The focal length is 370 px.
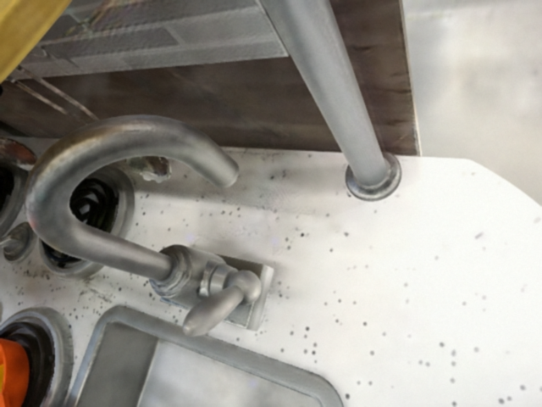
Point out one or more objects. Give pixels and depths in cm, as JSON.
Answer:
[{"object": "tap spout", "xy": [54, 185], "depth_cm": 15.4}, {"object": "tap lever", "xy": [243, 290], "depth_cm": 25.4}]

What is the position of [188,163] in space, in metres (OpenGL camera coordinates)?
(-0.040, 0.020, -0.180)

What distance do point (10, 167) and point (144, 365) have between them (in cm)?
34.5

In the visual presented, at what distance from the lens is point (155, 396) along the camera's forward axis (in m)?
0.384

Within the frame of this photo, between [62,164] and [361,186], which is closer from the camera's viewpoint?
[62,164]

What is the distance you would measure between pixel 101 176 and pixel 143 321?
186mm

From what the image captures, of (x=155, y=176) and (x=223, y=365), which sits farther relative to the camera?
(x=223, y=365)

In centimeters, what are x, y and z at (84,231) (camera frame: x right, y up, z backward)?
(-9.7, -1.4, -19.1)

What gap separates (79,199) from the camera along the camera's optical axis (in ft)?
1.358

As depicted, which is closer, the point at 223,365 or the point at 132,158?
the point at 132,158

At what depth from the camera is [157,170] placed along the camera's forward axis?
0.307 meters

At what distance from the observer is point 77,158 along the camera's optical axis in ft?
0.492

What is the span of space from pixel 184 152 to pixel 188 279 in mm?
114

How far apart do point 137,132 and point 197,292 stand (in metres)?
0.145

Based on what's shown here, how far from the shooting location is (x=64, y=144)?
150 millimetres

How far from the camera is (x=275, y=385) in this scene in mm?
338

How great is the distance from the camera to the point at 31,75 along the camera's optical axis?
0.664 ft

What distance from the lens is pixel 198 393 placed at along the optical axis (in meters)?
0.366
